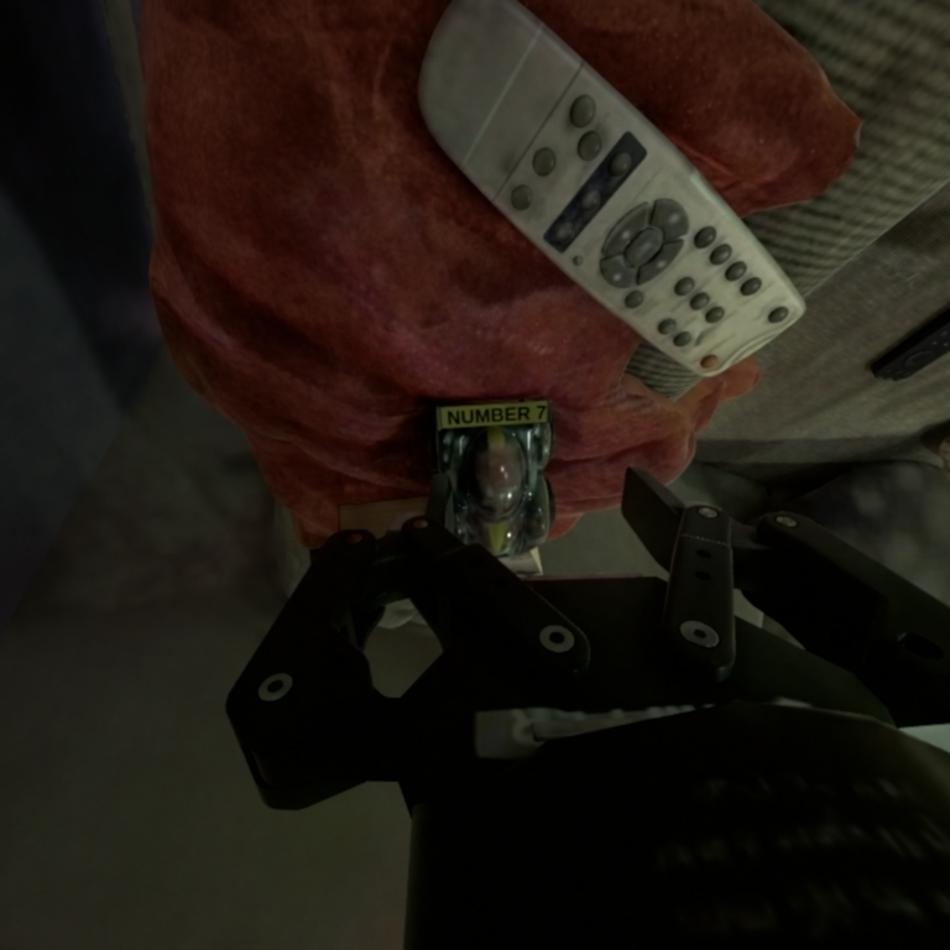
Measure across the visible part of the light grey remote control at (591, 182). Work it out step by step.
Real size ≈ 15.9 cm
Edges: (436, 27), (758, 349)
Size in pixels = √((758 − 436)² + (349 − 27)²) = 455 px
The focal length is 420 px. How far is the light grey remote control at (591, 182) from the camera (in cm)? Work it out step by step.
Depth = focal length × real size / size in pixels = 420 × 15.9 / 455 = 14.7 cm
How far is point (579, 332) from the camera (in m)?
0.178
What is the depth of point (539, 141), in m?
0.121
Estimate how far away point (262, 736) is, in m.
0.069
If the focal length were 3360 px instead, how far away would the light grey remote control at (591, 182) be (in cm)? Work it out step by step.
Depth = focal length × real size / size in pixels = 3360 × 15.9 / 455 = 117.4 cm
